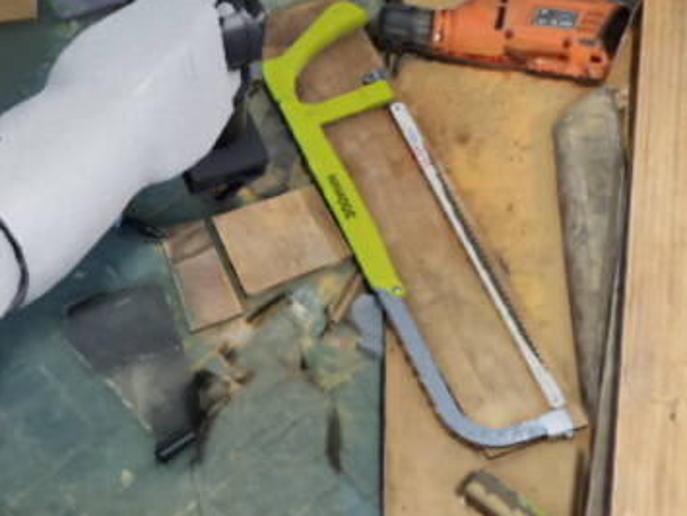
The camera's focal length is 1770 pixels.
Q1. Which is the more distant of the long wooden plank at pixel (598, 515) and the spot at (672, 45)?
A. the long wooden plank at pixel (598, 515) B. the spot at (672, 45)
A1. B

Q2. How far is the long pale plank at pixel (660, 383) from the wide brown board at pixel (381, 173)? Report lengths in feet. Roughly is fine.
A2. 1ft

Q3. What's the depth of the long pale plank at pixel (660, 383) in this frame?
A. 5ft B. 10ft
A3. A

